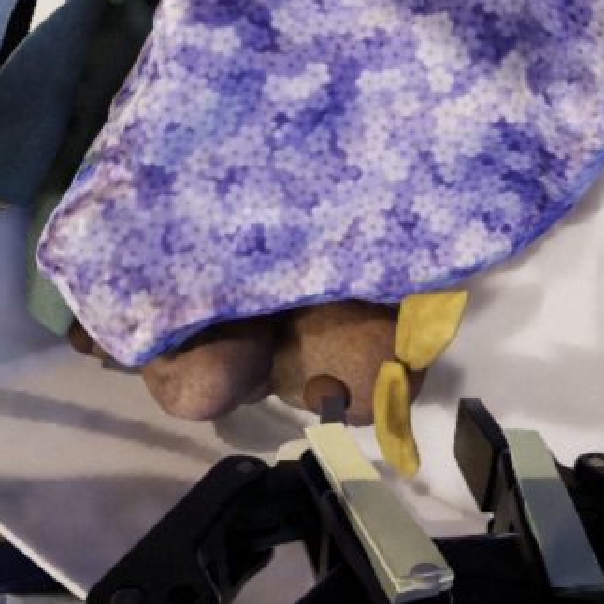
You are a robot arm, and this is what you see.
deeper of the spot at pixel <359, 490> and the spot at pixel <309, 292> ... The spot at pixel <309, 292>
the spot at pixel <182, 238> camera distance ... 0.18 m
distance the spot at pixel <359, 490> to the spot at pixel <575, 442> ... 0.20 m
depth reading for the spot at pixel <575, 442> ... 0.24 m
